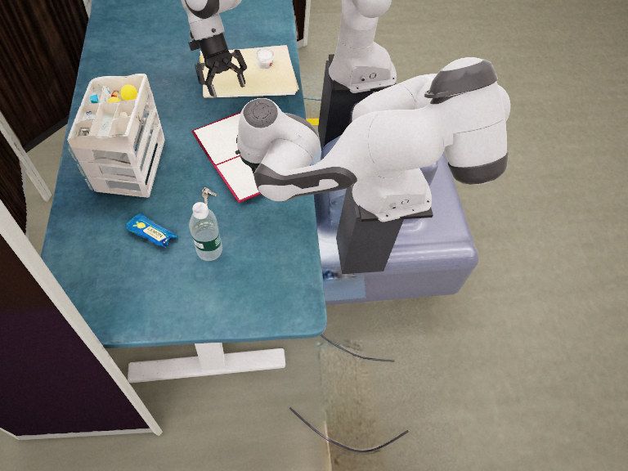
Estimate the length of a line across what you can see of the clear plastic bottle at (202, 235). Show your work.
Real size ≈ 6.2 cm
Edge pixels: (193, 238), (219, 232)
Size in the image = √((219 − 193)² + (238 − 232)²) = 27 px
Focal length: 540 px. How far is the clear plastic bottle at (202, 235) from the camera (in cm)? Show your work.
Depth = focal length × real size / size in the image = 540 × 6.2 / 27 = 124.0 cm
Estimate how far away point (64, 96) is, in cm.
211.2
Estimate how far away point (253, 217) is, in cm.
146.3
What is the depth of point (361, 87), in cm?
174.8
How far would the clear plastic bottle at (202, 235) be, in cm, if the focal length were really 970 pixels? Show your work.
Depth = focal length × real size / size in the image = 970 × 6.2 / 27 = 222.7 cm
